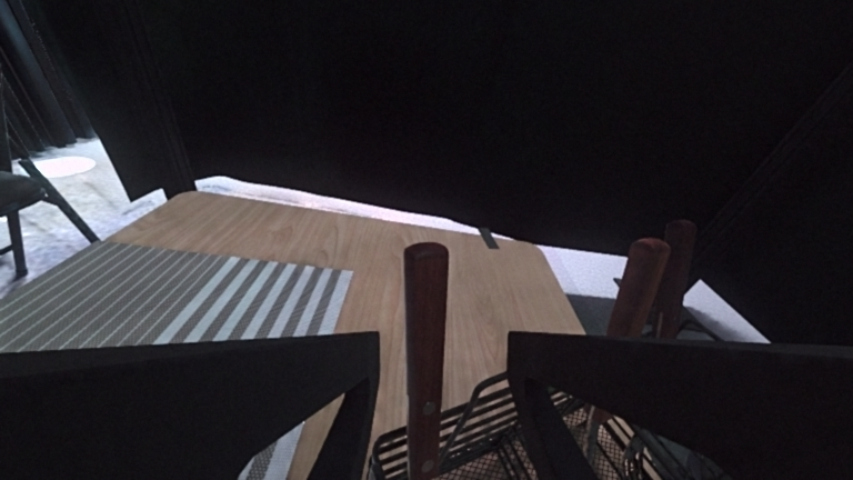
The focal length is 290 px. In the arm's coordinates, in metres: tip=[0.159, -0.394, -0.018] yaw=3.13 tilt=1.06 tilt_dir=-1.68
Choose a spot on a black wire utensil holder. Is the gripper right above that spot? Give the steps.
Black wire utensil holder: at (471, 455)
Spot straight below the gripper: (419, 421)
Gap right in the picture ≈ 0.051 m
Gap up in the picture ≈ 0.026 m (measured parallel to the ground, though from here the point appears below the landing spot)
Picture right, in the arm's axes = (cos(yaw), sin(yaw)) = (cos(3.13), sin(3.13)) = (-1.000, 0.012)
Picture up, in the arm's axes = (-sin(yaw), cos(yaw)) = (-0.012, -1.000)
Move = gap right * picture right + gap up * picture up = 0.051 * (-1.000, 0.012) + 0.026 * (-0.012, -1.000) = (-0.051, -0.025) m
New position = tip + move = (0.159, -0.394) + (-0.051, -0.025) = (0.108, -0.419) m
Distance to move = sqrt((-0.051)^2 + (-0.025)^2) = 0.057 m
Lined up (within 0.02 m)? 0.057 >= 0.02, so no
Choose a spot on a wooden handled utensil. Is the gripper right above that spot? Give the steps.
Wooden handled utensil: at (635, 296)
Spot straight below the gripper: (419, 421)
Gap right in the picture ≈ 0.093 m
Gap up in the picture ≈ 0.043 m
Picture right, in the arm's axes = (cos(yaw), sin(yaw)) = (cos(3.13), sin(3.13)) = (-1.000, 0.012)
Picture up, in the arm's axes = (-sin(yaw), cos(yaw)) = (-0.012, -1.000)
Move = gap right * picture right + gap up * picture up = 0.093 * (-1.000, 0.012) + 0.043 * (-0.012, -1.000) = (-0.094, -0.042) m
New position = tip + move = (0.159, -0.394) + (-0.094, -0.042) = (0.065, -0.436) m
Distance to move = sqrt((-0.094)^2 + (-0.042)^2) = 0.103 m
Lined up (within 0.02 m)? 0.103 >= 0.02, so no
